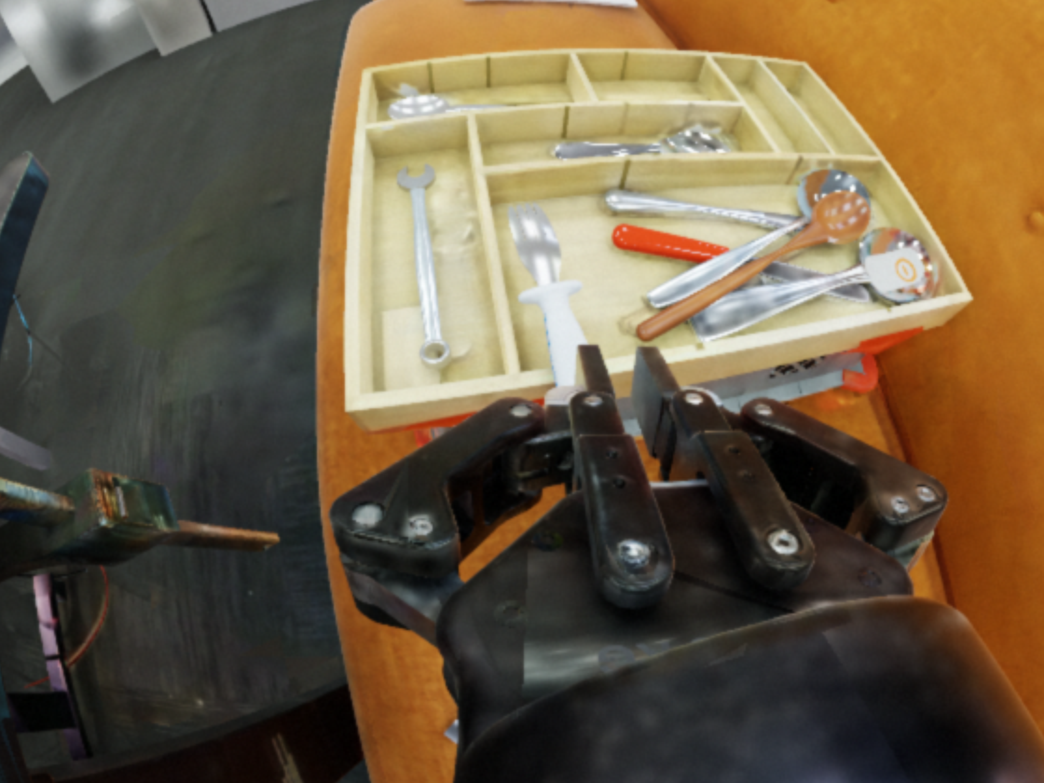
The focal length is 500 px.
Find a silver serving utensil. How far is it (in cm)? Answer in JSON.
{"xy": [817, 189], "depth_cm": 35.3}
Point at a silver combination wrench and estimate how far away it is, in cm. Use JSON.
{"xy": [422, 185], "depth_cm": 33.6}
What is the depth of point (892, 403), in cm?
41.6
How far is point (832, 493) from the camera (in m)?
0.107
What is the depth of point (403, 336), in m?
0.280
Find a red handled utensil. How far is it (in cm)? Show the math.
Location: (634, 239)
Edges: (611, 234), (716, 255)
Span in pixels = √((716 - 611)² + (255 - 234)²) = 107 px
Actual span ≈ 7.1 cm
Distance from the camera = focal length × actual span / span in pixels = 500 × 7.1 / 107 = 33.2 cm
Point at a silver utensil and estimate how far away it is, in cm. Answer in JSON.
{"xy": [657, 202], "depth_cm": 33.4}
